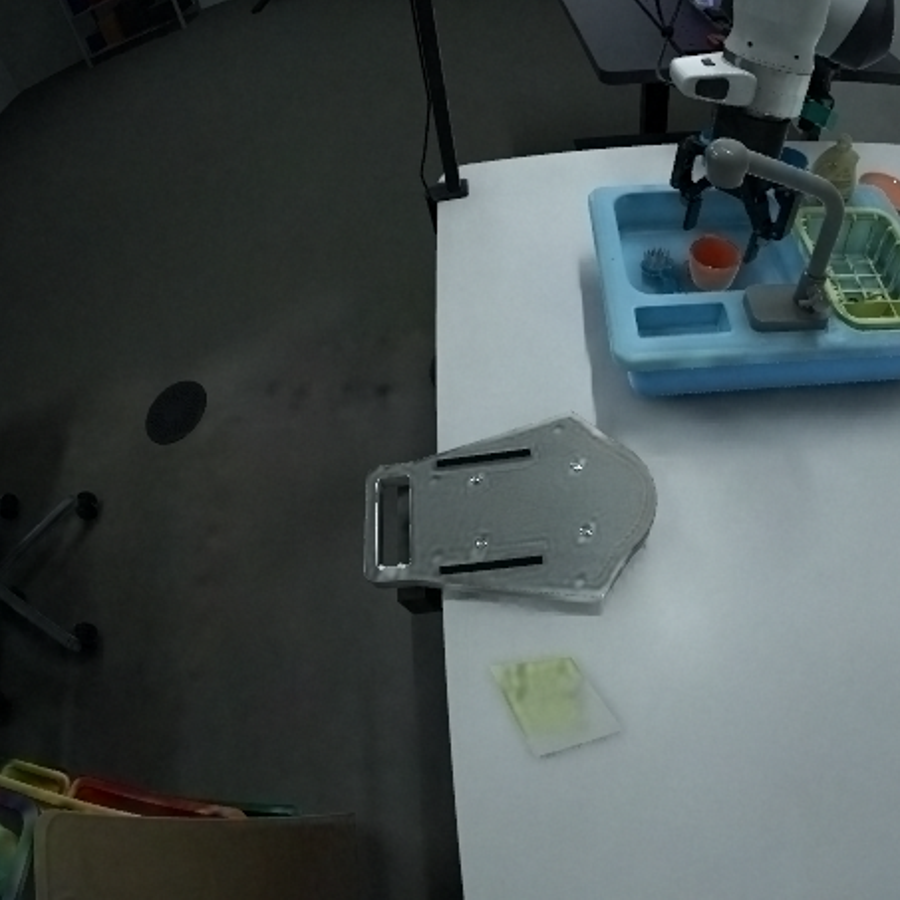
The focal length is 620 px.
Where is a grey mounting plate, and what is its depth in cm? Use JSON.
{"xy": [557, 491], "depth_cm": 57.5}
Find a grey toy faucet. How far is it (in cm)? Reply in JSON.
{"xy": [757, 302], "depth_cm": 55.7}
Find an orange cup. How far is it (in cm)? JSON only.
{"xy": [706, 273], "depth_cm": 63.9}
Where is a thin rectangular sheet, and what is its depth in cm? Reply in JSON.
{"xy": [555, 702], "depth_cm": 48.8}
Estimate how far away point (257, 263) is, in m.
1.84
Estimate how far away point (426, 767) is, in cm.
102.8
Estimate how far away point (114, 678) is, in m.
1.14
